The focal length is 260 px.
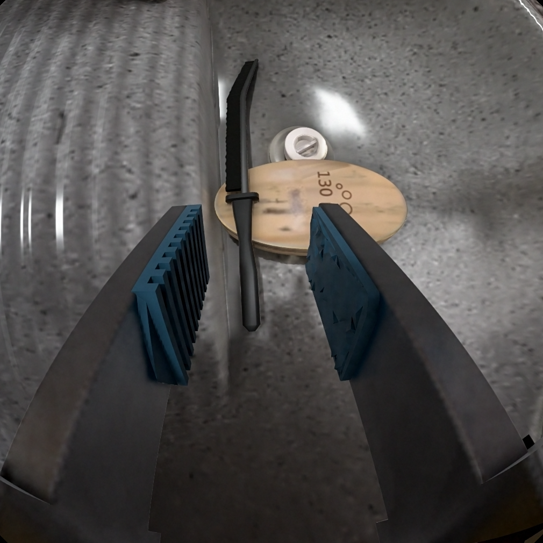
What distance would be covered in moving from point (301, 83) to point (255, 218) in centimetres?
15.2

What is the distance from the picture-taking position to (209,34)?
0.539 feet

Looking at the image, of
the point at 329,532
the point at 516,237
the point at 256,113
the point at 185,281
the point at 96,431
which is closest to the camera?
the point at 96,431

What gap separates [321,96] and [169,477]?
1.032 feet

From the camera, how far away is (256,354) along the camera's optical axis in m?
0.179

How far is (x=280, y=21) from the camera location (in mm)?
165

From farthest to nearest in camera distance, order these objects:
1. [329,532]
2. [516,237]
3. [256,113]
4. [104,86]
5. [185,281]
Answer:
[256,113]
[516,237]
[104,86]
[329,532]
[185,281]

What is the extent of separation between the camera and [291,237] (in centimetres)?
16.3

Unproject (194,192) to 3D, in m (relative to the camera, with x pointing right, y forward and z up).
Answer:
(-0.044, 0.142, 0.045)

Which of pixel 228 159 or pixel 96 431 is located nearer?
pixel 96 431

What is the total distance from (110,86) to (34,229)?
0.092 metres

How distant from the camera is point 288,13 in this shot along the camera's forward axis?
0.519ft

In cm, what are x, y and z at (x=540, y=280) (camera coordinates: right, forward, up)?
(18.4, 11.1, -0.6)

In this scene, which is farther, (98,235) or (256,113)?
(256,113)

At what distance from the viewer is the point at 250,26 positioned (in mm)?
167

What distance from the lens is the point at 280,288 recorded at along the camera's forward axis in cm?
20.4

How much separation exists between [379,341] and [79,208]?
0.454ft

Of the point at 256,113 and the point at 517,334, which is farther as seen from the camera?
the point at 256,113

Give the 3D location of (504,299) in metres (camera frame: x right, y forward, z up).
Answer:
(0.165, 0.133, -0.020)

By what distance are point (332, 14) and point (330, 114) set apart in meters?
0.108

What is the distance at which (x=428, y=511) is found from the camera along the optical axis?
0.017 m

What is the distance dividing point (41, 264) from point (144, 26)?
0.173 m

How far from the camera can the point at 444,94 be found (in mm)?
160
